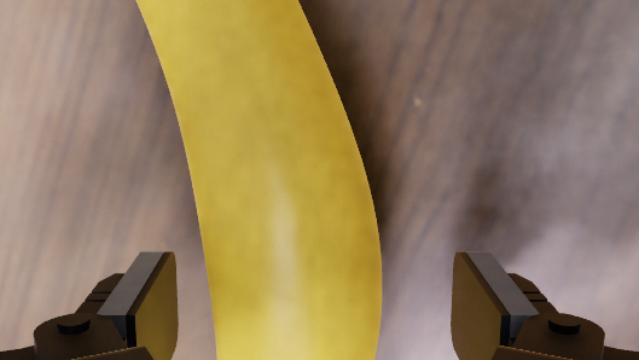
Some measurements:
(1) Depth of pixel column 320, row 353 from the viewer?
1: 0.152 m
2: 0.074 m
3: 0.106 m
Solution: 1: 0.152 m
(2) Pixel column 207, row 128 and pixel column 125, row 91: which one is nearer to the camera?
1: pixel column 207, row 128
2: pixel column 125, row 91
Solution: 1: pixel column 207, row 128
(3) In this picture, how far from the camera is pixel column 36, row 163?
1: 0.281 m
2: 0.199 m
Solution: 2: 0.199 m
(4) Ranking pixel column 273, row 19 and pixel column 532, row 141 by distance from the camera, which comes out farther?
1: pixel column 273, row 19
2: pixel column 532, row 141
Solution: 2: pixel column 532, row 141
